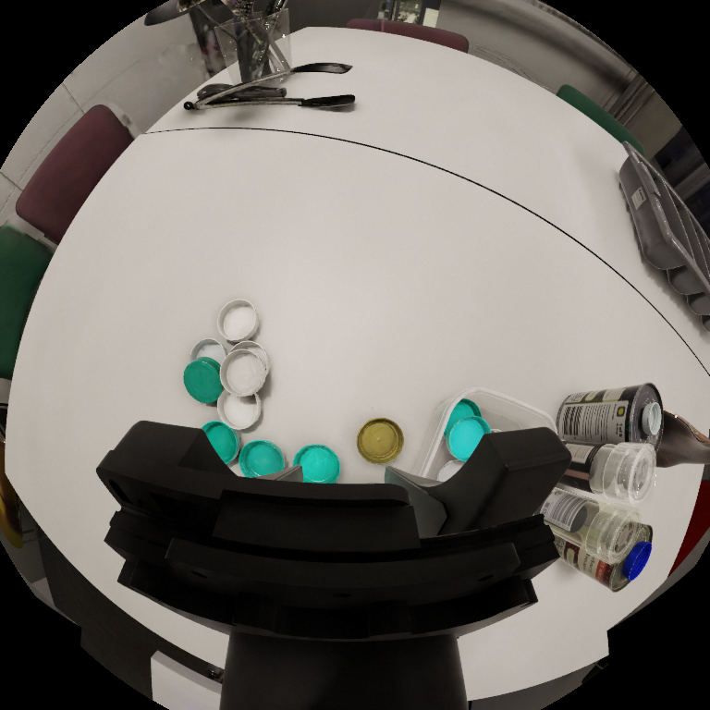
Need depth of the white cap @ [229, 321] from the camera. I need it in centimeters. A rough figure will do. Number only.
25
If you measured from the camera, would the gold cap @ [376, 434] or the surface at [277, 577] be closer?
surface at [277, 577]
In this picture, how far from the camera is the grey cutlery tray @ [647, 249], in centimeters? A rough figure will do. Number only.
28
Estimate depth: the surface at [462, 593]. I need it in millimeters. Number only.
30
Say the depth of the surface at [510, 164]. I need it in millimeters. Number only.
312
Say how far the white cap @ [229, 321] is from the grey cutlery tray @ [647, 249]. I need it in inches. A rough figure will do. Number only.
27
